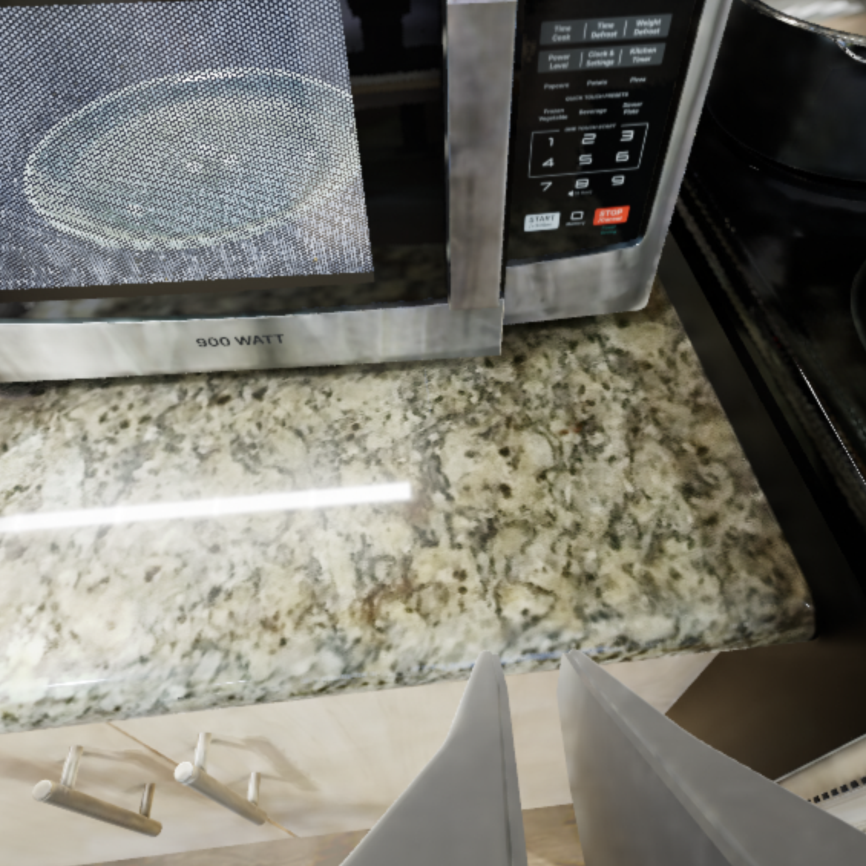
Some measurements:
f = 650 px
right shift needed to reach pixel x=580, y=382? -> Yes
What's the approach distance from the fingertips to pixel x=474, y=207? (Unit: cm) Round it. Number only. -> 21
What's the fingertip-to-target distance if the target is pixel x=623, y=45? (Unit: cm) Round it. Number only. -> 28
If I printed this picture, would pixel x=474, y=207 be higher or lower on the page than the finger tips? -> Higher
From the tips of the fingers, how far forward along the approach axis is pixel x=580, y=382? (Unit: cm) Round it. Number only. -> 29
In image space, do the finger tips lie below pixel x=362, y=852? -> No
